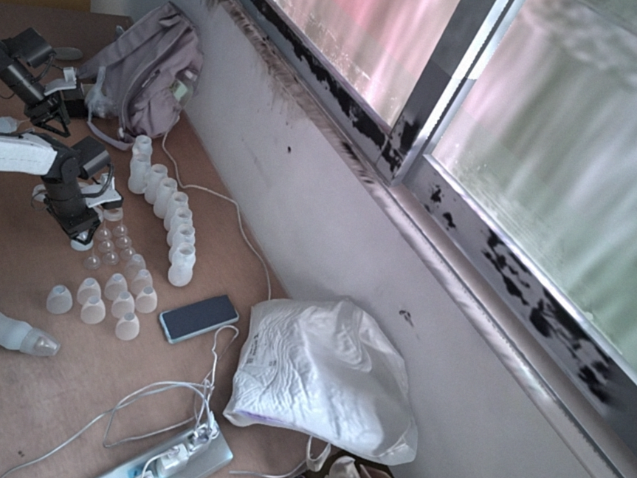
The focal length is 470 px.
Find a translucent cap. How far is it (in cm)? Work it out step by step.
Location: (90, 309)
Edge pixels: (93, 295), (93, 324)
Size in the image = 324 - 295 = 29 px
True size ≈ 6.0 cm
Depth = focal length * true size / size in the image = 470 * 6.0 / 29 = 97.2 cm
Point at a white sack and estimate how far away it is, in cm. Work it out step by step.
Location: (329, 386)
Edge pixels: (241, 348), (408, 392)
Size in the image = sqrt((408 - 241)^2 + (392 - 348)^2) = 173 px
True size ≈ 34.5 cm
Depth = focal length * true size / size in the image = 470 * 34.5 / 173 = 93.7 cm
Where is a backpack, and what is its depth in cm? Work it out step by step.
Location: (143, 76)
Edge pixels: (110, 43), (179, 113)
Size in the image = sqrt((179 - 110)^2 + (113 - 43)^2) = 98 px
True size ≈ 30.9 cm
Depth = focal length * true size / size in the image = 470 * 30.9 / 98 = 148.2 cm
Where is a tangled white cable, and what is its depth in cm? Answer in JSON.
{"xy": [127, 397], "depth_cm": 79.6}
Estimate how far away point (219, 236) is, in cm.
122.1
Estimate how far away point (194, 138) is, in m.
1.487
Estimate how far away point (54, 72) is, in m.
1.479
